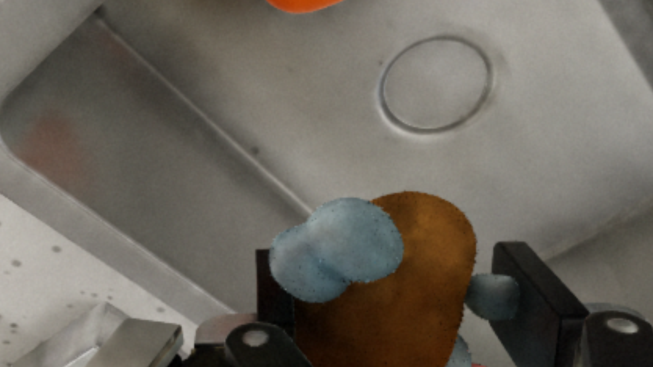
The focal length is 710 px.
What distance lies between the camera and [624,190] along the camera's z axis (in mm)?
295

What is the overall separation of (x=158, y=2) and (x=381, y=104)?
86 mm

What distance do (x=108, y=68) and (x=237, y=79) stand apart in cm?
4.5

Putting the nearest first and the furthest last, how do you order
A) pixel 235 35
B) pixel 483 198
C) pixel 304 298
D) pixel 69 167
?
pixel 304 298
pixel 69 167
pixel 235 35
pixel 483 198

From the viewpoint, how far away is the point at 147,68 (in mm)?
242

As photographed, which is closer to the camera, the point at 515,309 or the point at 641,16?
the point at 515,309

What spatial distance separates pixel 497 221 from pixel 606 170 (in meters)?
0.046

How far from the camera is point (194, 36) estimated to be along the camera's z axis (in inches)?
9.35

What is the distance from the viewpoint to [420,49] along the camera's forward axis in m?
0.250

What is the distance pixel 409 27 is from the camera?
242mm

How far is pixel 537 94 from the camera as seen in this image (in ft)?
0.863

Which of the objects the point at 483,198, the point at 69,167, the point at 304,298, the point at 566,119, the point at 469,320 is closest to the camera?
the point at 304,298

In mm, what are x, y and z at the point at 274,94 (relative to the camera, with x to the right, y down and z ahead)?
(-19, -31, 254)

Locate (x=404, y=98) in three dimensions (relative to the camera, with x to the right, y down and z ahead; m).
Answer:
(0.028, -0.031, 0.262)

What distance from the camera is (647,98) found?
26.7cm

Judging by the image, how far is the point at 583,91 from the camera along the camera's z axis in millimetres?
264

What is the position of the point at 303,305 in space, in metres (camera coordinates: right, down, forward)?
(-0.005, 0.024, 0.142)

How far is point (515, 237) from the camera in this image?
0.308 meters

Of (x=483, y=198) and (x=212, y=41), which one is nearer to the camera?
(x=212, y=41)

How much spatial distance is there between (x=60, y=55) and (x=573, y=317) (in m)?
0.159

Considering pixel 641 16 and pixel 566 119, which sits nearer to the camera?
pixel 641 16

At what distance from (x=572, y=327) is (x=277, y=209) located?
15.5 centimetres

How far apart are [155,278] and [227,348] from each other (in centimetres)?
10.1
